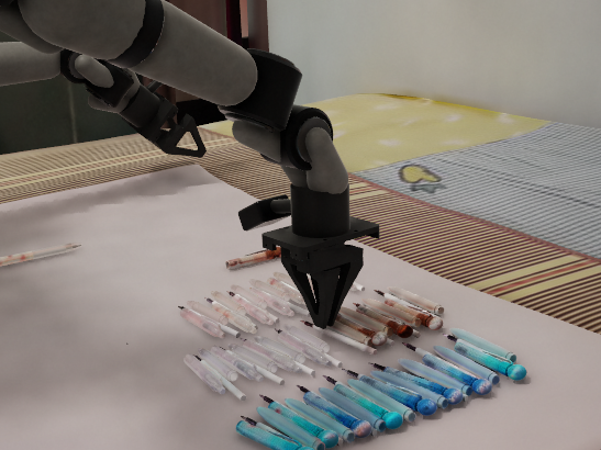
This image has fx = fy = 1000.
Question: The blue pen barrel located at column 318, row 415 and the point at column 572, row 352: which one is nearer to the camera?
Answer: the blue pen barrel located at column 318, row 415

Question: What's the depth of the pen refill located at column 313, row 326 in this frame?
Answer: 1017mm

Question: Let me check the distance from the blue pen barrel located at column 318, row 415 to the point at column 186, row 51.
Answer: 314mm

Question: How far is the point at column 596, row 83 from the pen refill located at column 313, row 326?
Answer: 963mm

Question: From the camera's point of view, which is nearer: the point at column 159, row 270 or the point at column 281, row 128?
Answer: the point at column 281, row 128

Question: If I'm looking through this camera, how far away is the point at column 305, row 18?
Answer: 2408mm

